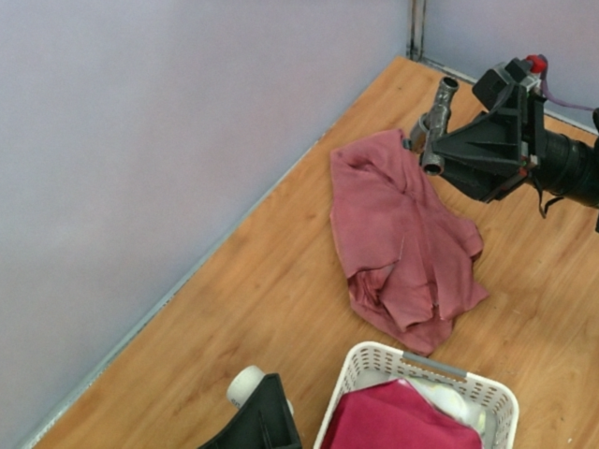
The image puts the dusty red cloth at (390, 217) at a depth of 0.882 metres.
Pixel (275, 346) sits 0.828 metres from the camera.
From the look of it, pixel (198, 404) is 0.797 metres from the camera.
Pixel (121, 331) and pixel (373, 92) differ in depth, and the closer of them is pixel (121, 331).
